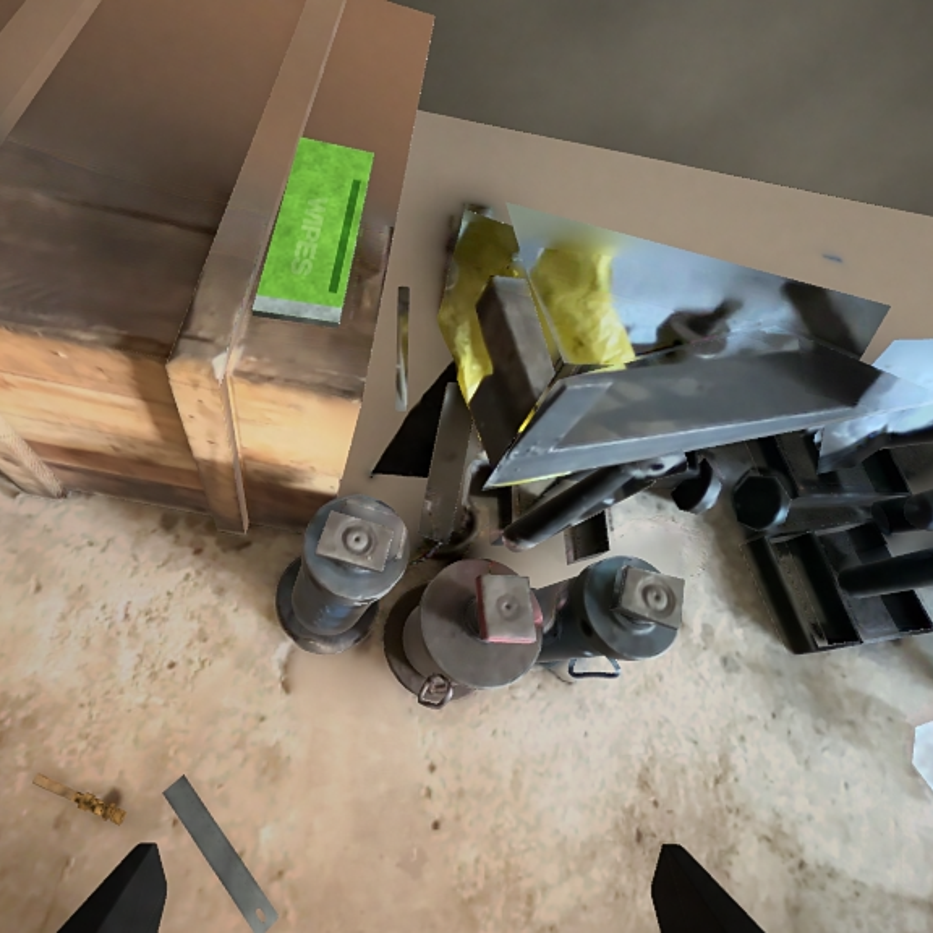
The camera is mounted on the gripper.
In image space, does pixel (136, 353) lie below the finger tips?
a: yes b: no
b
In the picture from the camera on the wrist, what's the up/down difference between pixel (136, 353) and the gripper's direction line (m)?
up by 0.020 meters
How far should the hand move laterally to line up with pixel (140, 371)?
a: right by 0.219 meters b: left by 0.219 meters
b
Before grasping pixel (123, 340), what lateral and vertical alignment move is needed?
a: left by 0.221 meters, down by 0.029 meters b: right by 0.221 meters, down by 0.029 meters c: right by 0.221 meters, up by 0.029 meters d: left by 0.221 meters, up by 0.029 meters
d
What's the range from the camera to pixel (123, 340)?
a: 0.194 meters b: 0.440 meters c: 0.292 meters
b
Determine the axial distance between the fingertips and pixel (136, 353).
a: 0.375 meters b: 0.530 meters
a
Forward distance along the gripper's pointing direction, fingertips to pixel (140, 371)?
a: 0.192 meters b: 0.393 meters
b
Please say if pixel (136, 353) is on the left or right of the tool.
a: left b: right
a
